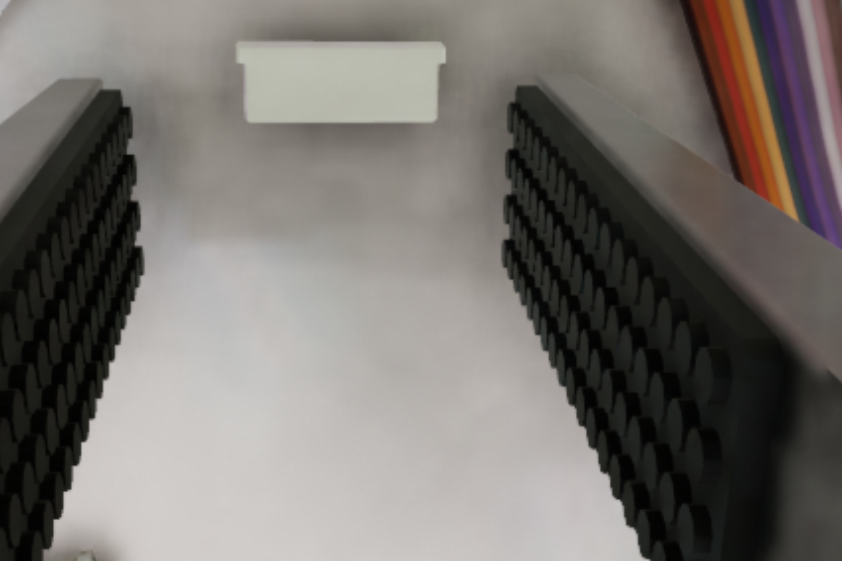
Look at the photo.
how long is the thing, the white plastic cap seen at (343,84)
Tell me briefly. Answer: Probably 0.02 metres.
Estimate depth: the white plastic cap seen at (343,84). Tell me briefly. Answer: Roughly 0.13 metres from the viewpoint.
